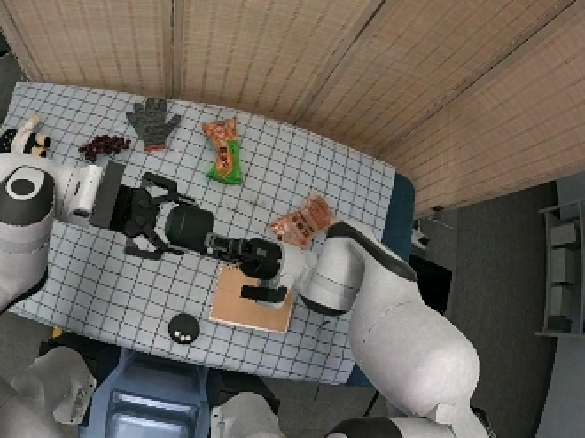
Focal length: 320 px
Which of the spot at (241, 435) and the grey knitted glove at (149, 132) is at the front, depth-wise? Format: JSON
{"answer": "spot at (241, 435)"}

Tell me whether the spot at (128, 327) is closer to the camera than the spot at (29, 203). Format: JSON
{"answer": false}

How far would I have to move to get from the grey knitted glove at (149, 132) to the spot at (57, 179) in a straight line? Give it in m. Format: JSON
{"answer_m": 0.49}

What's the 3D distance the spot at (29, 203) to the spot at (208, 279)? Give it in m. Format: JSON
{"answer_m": 0.55}

